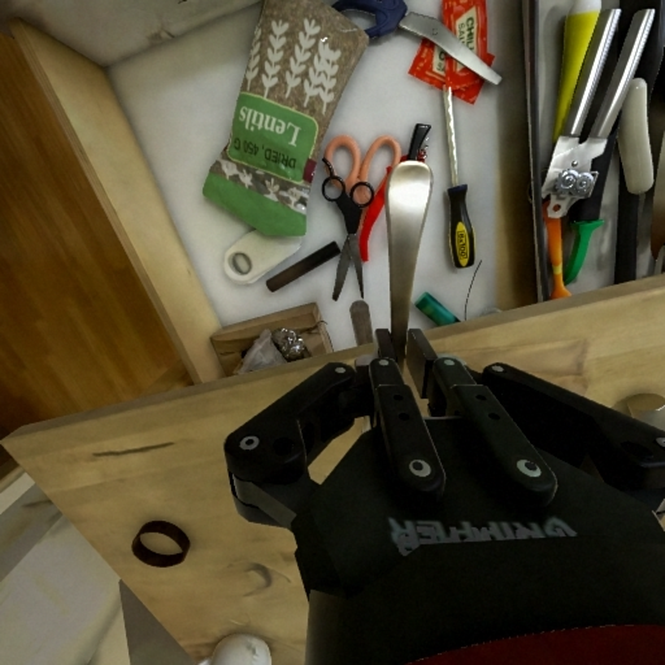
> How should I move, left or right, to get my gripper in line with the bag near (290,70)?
To grasp the bag near (290,70), the jaws have to slide left.
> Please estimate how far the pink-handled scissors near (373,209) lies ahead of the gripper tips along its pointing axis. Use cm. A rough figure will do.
Moving straight along its axis, the tool tip reaches the level of the pink-handled scissors near (373,209) after 23 centimeters.
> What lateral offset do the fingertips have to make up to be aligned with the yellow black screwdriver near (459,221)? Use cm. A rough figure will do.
The lateral offset of the yellow black screwdriver near (459,221) from the gripper fingertips is 11 centimeters to the right.
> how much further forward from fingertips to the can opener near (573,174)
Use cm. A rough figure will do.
The approach-axis offset between the TCP and the can opener near (573,174) is 21 centimeters.
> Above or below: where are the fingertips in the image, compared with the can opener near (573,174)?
The fingertips appear below the can opener near (573,174) in the image.
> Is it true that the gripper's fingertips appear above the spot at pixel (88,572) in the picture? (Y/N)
Y.
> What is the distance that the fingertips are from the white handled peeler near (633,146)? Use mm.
The white handled peeler near (633,146) sits 371 millimeters from the gripper's fingertips.
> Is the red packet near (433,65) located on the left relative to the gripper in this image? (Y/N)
N
